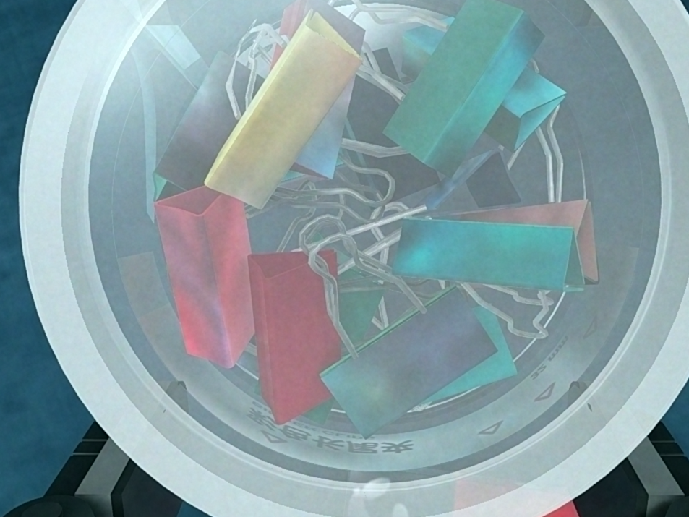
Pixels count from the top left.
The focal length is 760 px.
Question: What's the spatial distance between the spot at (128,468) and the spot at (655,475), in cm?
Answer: Somewhere around 7.7 cm.

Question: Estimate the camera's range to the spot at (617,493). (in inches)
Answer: Close to 4.5 in.

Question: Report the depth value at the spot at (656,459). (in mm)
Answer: Roughly 113 mm from the viewpoint.

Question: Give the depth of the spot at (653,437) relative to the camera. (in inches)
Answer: That's 5.0 in.

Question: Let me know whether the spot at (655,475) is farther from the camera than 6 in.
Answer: nope

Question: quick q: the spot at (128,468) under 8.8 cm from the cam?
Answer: nope

